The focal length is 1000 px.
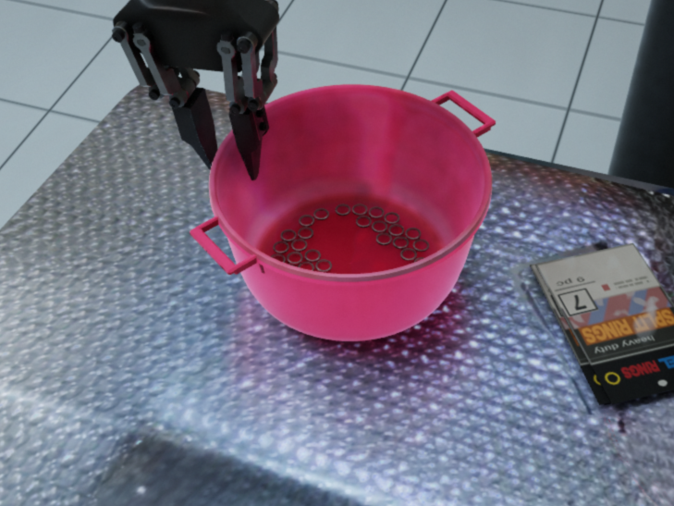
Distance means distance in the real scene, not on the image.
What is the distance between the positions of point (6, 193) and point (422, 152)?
1282 mm

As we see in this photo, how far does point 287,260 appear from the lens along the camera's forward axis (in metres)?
0.65

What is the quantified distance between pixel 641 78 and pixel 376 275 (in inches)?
17.18

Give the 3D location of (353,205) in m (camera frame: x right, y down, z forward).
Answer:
(0.011, -0.032, 0.686)

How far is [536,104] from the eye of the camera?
190.1 cm

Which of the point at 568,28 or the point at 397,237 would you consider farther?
the point at 568,28

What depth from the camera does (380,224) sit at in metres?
0.67

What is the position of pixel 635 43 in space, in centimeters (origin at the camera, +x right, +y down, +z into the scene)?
(60.2, -42.1, 202.2)

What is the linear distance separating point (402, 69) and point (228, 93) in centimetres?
146.6

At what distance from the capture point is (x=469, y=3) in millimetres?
2132

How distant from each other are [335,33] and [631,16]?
0.62m

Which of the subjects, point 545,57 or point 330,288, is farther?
point 545,57

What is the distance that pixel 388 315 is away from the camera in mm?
574

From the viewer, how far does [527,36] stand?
6.716ft

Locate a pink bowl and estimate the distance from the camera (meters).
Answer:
(330,124), 0.660 meters

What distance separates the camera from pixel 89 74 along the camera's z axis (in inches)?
78.38

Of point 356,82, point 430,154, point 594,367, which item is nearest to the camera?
point 594,367

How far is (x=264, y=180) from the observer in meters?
0.66
